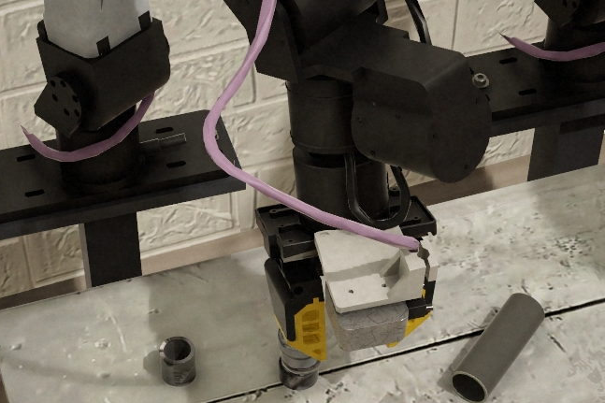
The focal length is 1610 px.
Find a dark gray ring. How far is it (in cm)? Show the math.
Position in the image: (296, 385)
Edges: (278, 371), (315, 382)
Apparent size = sqrt((315 - 278)^2 + (382 - 371)^2) = 39 px
Real size ≈ 2.7 cm
Depth = focal length * real size / apparent size = 1610 * 2.7 / 39 = 111.5 cm
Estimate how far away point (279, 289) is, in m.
1.006
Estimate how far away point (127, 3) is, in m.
1.104
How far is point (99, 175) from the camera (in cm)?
120.4
